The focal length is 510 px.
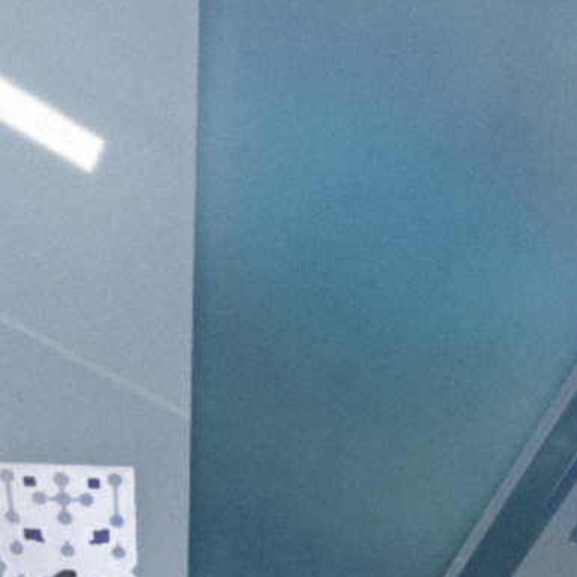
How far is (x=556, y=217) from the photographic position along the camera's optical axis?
0.473 ft

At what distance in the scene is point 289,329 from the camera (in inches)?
5.50

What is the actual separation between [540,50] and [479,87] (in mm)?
14

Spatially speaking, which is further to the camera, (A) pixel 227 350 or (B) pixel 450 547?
(B) pixel 450 547

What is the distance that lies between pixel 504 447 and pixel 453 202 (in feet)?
0.236

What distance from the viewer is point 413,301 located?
143mm

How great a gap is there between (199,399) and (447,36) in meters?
0.101

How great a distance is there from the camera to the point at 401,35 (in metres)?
0.131

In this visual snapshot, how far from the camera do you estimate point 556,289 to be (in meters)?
0.148

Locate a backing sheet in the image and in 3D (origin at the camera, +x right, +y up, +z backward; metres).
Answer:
(71,24), at (-0.047, 0.055, -0.116)

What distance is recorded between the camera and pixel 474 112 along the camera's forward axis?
0.448 feet

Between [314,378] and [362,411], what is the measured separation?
0.017 m

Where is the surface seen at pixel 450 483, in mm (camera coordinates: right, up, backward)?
(48, -60, -156)

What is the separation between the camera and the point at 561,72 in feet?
0.452

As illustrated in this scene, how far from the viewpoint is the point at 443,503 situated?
0.515 feet

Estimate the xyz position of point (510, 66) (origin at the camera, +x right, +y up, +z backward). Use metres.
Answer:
(0.046, 0.045, -0.136)
